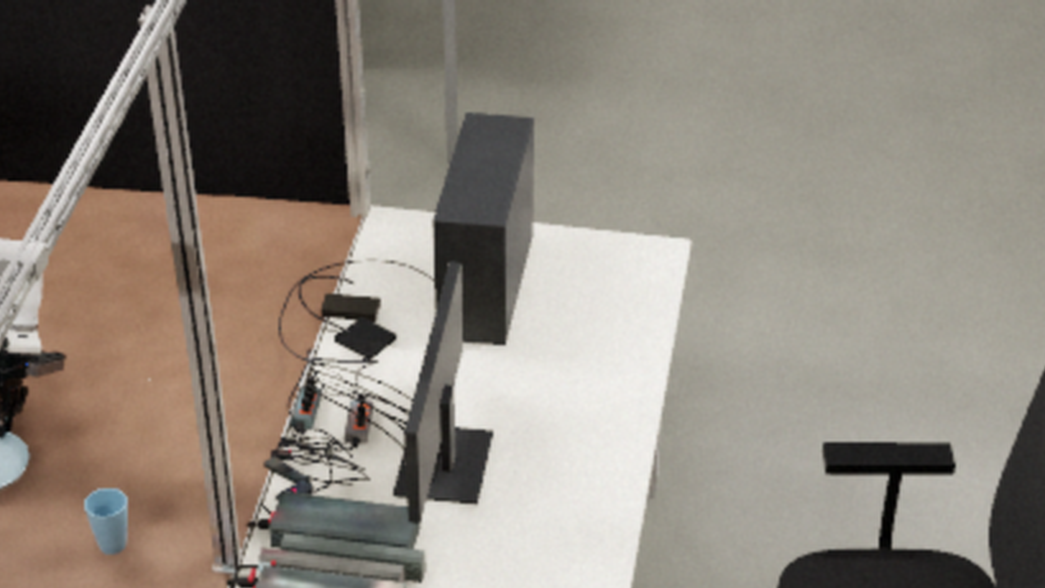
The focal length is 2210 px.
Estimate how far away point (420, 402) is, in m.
4.070
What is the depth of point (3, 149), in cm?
506.4
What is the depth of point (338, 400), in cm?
455.3
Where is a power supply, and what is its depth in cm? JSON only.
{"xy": [374, 525], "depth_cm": 419.1}
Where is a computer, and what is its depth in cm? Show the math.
Position in the image: (494, 213)
Opposite edges: (482, 112), (482, 345)
Span in pixels = 345 − 112 = 233 px
Physical span ≈ 51.6 cm
Distance = focal length × physical span / span in pixels = 2210 × 51.6 / 233 = 489.4 cm
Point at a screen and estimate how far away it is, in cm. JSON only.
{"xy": [443, 361], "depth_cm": 426.3}
